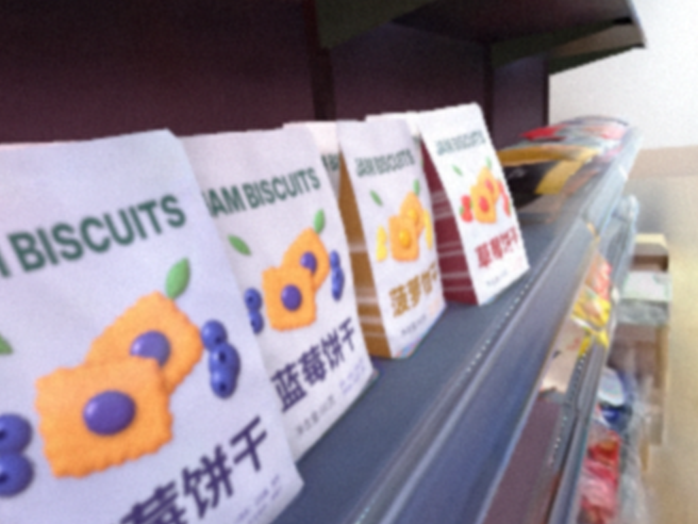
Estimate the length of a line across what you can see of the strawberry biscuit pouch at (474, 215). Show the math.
Real size ≈ 15.0 cm
Edges: (456, 106), (489, 300)
Size in the image = √((489 − 456)² + (300 − 106)²) = 197 px
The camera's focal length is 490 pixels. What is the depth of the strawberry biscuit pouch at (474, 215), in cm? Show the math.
Depth = focal length × real size ÷ size in the image = 490 × 15.0 ÷ 197 = 37.3 cm
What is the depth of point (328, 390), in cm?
22.9
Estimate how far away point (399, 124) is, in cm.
32.3
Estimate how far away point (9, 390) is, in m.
0.117
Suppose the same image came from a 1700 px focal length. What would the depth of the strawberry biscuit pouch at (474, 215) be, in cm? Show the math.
Depth = focal length × real size ÷ size in the image = 1700 × 15.0 ÷ 197 = 129.4 cm
